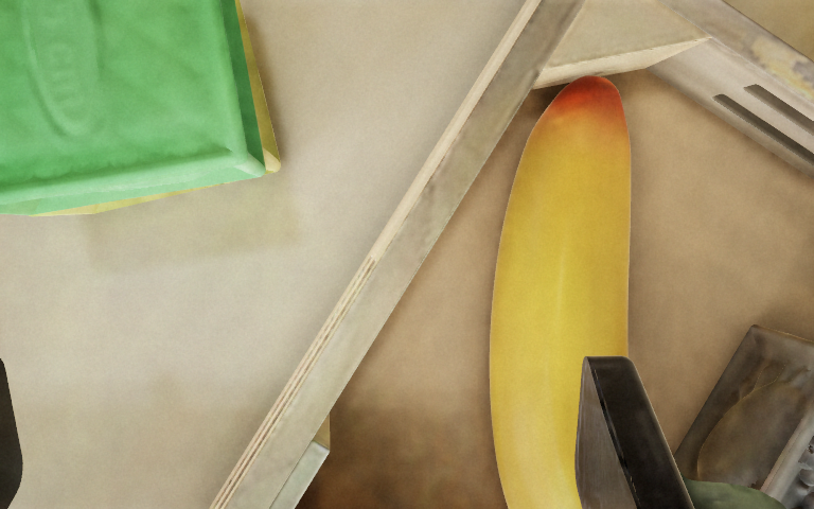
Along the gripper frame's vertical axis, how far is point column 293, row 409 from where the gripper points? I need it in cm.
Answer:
Move 4.4 cm down.
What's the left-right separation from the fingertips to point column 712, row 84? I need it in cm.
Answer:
Close to 9.7 cm to the right.
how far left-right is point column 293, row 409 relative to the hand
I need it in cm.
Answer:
Roughly 0.9 cm to the left.
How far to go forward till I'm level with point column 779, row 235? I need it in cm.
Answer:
12.5 cm along the approach axis.
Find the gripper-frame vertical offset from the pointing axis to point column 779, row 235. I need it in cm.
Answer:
Go 3.1 cm down.
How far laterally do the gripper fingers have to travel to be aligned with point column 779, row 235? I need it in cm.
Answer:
Just about 12.4 cm to the right.
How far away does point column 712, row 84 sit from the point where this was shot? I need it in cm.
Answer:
The depth is 25.6 cm.
